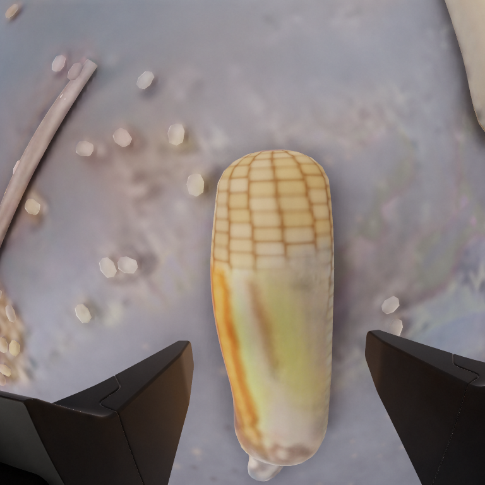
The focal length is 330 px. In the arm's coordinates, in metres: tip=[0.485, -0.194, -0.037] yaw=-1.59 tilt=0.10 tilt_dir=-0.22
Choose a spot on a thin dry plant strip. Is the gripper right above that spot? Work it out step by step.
Thin dry plant strip: pixel (22, 175)
Where the gripper would land: (272, 320)
Error right in the image ≈ -0.114 m
Error up in the image ≈ 0.070 m
Image right, in the arm's axes = (cos(yaw), sin(yaw)) = (cos(-1.59), sin(-1.59)) = (-0.019, -1.000)
Image up, in the arm's axes = (-sin(yaw), cos(yaw)) = (1.000, -0.019)
Move = error right × image right + error up × image up = -0.114 × (-0.019, -1.000) + 0.070 × (1.000, -0.019) = (0.072, 0.113) m
Target = tip + move = (0.485, -0.194) + (0.072, 0.113) = (0.557, -0.081) m
Distance to move = √(0.072² + 0.113²) = 0.134 m
Lined up (within 0.02 m)? 0.134 ≥ 0.02, so no
